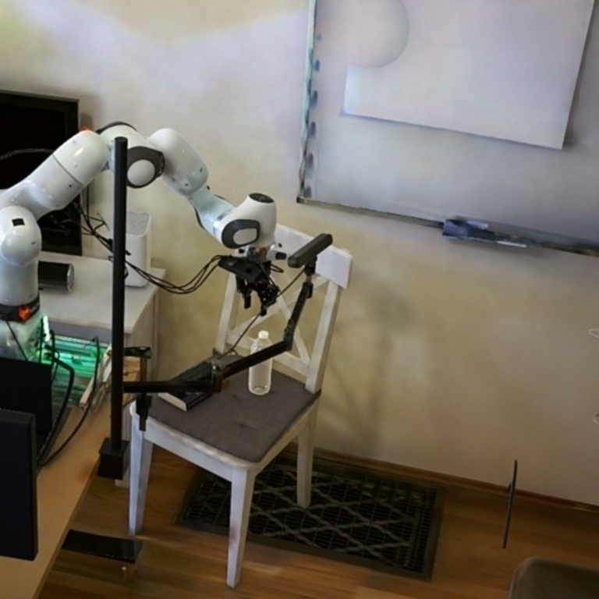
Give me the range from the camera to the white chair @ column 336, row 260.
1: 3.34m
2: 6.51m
1: 3.34m

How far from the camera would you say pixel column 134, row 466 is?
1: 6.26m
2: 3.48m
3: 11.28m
2: 3.48m

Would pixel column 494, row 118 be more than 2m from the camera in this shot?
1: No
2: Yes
2: Yes

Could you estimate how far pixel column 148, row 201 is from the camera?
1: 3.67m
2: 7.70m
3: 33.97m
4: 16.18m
1: 3.67m

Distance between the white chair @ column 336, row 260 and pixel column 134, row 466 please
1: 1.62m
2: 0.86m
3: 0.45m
2: 0.86m

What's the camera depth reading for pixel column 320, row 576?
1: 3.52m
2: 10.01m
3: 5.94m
1: 3.52m

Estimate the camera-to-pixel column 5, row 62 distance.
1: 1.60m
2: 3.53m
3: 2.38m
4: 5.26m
2: 3.53m

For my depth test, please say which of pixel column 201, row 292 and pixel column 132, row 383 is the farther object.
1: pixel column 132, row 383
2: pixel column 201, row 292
2: pixel column 201, row 292

